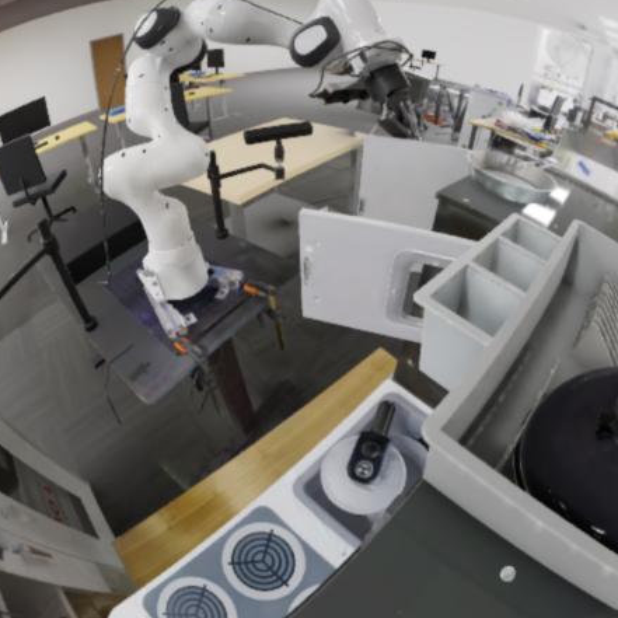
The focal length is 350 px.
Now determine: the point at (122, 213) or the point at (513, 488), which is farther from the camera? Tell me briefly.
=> The point at (122, 213), I'd say.
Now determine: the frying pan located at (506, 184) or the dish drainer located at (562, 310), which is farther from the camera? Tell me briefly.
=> The frying pan, I'd say.
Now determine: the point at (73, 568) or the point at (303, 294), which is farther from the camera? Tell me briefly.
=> The point at (73, 568), I'd say.
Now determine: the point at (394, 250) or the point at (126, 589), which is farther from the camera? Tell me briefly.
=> The point at (126, 589), I'd say.
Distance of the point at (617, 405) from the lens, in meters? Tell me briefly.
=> Somewhere near 0.102 meters.
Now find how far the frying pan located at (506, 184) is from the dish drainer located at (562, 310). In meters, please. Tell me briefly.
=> I'd say 0.184 meters.
